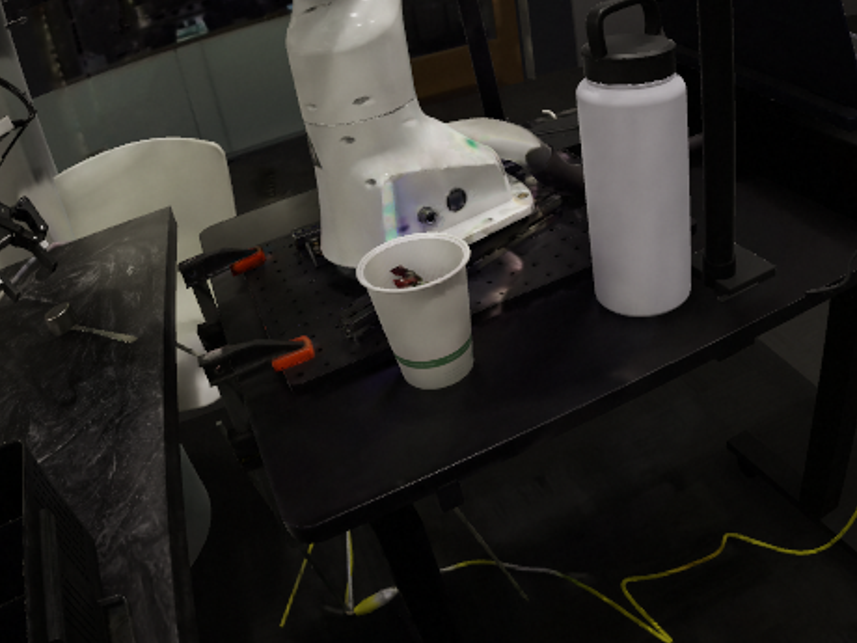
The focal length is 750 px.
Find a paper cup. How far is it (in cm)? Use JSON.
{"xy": [433, 314], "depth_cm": 57.3}
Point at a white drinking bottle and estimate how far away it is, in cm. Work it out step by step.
Pixel: (628, 181)
Edges: (583, 160), (689, 150)
Apparent size = √((689 - 583)² + (160 - 150)²) = 106 px
Real size ≈ 8.8 cm
Depth = focal length · real size / apparent size = 750 · 8.8 / 106 = 62.3 cm
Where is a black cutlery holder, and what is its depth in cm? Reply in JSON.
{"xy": [19, 576], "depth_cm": 40.4}
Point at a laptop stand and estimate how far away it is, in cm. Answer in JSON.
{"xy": [839, 181], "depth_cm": 76.2}
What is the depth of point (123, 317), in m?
0.807
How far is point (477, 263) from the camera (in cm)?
74.4
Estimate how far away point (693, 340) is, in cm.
63.6
